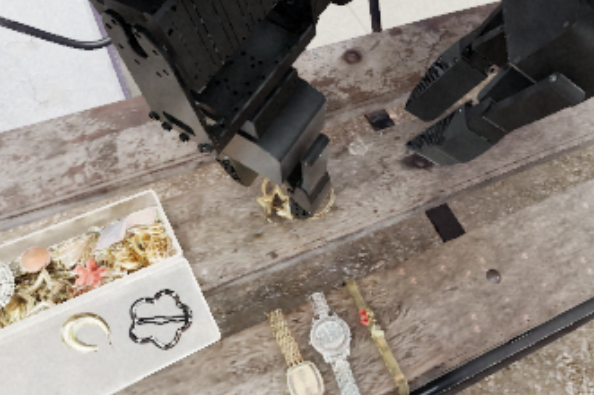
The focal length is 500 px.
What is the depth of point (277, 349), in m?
0.400
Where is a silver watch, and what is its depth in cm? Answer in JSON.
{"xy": [336, 340], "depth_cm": 40.3}
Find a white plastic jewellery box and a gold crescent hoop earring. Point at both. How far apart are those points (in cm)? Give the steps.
White plastic jewellery box: pixel (9, 359), depth: about 35.8 cm
Gold crescent hoop earring: pixel (69, 327), depth: about 36.7 cm
Gap across the image: about 4.3 cm
Depth gap = 36.7 - 35.8 = 0.9 cm
Total distance = sqrt(gap across the image^2 + depth gap^2) = sqrt(4.3^2 + 0.9^2) = 4.4 cm
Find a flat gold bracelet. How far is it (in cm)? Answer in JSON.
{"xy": [404, 390], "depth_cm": 39.5}
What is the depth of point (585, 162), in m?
1.150
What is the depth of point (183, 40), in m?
0.193
